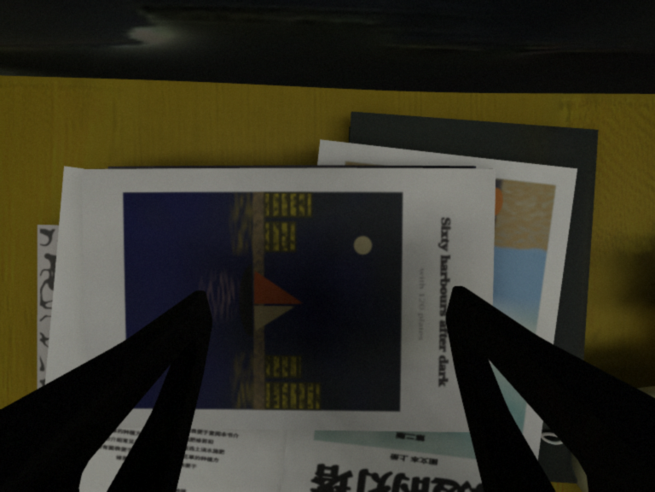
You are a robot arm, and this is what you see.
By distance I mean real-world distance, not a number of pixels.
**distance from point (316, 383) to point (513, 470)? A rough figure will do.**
Straight line: 5 inches.

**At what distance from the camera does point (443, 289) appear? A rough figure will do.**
Somewhere near 8 inches.

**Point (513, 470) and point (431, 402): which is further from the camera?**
Farther: point (431, 402)

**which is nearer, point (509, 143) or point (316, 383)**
That's point (316, 383).

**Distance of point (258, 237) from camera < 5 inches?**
No.

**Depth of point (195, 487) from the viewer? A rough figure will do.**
Roughly 10 inches from the viewpoint.

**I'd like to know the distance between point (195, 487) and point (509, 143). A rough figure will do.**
~13 inches

